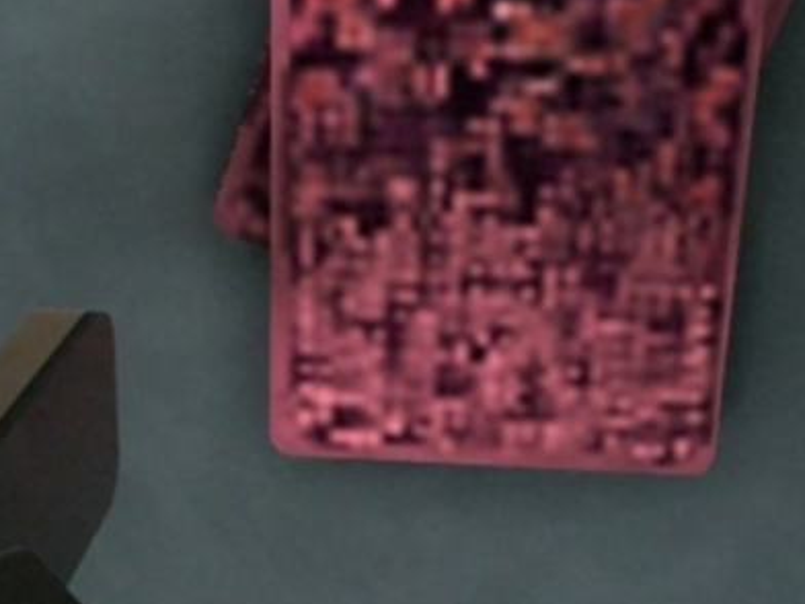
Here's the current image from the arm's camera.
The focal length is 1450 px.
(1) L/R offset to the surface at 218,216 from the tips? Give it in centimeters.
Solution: 4.0 centimeters left
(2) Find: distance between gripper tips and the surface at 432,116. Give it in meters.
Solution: 0.040 meters
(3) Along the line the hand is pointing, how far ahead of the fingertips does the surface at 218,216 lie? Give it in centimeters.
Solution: 3.6 centimeters
